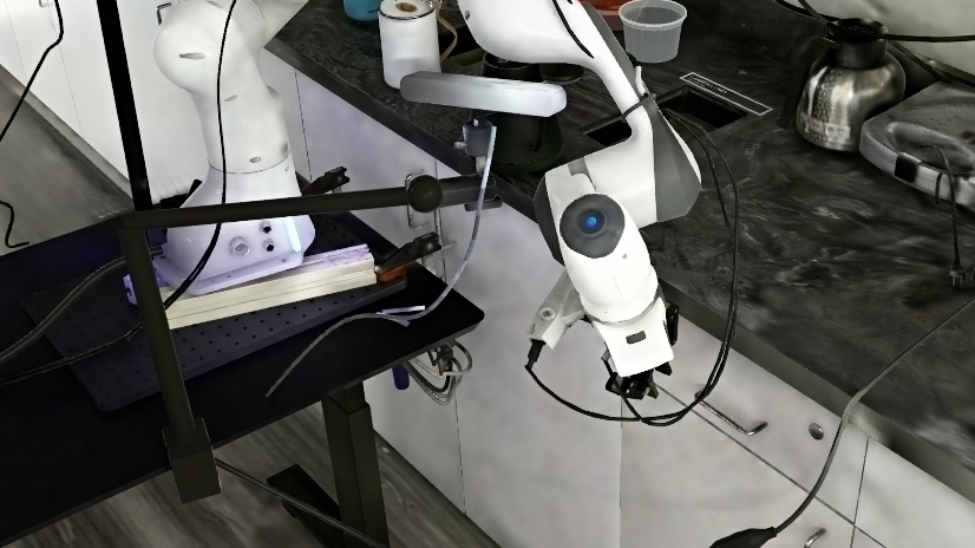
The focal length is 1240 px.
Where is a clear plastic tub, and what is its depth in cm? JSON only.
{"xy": [650, 39], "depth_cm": 209.8}
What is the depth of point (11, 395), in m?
1.587
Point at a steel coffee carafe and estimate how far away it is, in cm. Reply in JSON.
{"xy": [854, 92], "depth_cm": 180.1}
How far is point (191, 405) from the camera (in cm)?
156.9
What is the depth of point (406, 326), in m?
1.708
